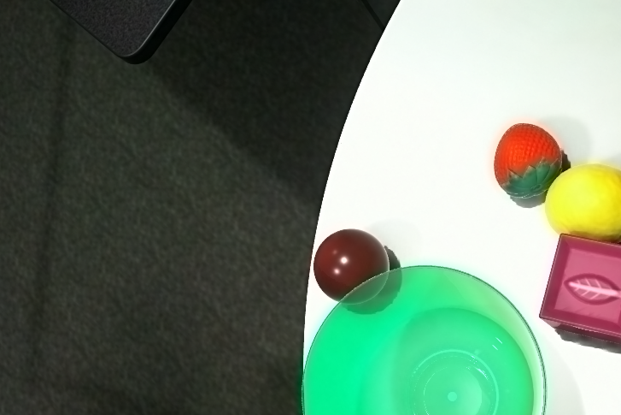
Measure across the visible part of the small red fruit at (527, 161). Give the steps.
Real span ~ 4.8 cm
Edges: (527, 123), (527, 197)
Span in the image = 197 - 123 = 74 px
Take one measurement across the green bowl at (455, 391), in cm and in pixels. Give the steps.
Real span ~ 15.2 cm
Edges: (301, 392), (547, 392)
Span in the image = 547 - 301 = 246 px
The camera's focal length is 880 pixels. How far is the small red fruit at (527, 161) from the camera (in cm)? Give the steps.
Distance = focal length * real span / span in the image = 880 * 4.8 / 74 = 57.1 cm
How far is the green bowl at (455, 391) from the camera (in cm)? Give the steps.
Distance = focal length * real span / span in the image = 880 * 15.2 / 246 = 54.4 cm
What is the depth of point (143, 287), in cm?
158.0
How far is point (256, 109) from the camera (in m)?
1.539
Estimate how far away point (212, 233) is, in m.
1.543
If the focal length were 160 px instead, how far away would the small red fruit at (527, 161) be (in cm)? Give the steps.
Distance = focal length * real span / span in the image = 160 * 4.8 / 74 = 10.4 cm
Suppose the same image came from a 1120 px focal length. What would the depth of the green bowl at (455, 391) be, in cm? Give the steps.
Distance = focal length * real span / span in the image = 1120 * 15.2 / 246 = 69.2 cm
